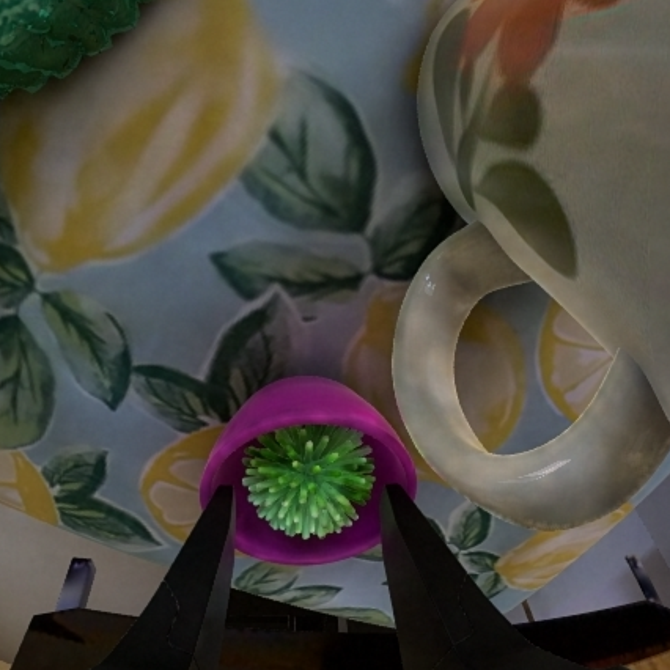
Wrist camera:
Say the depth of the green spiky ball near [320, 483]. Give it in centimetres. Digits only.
12.3
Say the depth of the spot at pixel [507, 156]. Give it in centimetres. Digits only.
6.7
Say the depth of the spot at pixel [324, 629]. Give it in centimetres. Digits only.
138.7
